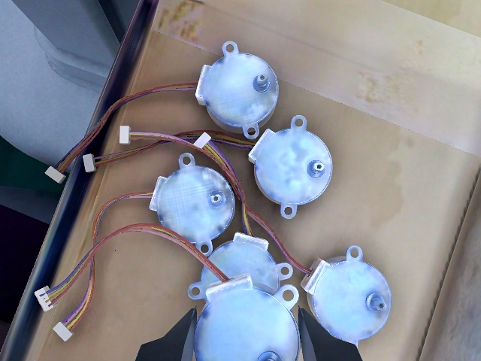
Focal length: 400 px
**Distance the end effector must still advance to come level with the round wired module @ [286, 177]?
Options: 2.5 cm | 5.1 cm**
5.1 cm

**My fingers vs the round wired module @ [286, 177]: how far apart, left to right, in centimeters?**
2.0 cm right

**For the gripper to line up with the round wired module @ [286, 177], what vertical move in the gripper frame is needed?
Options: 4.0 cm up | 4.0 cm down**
4.0 cm up

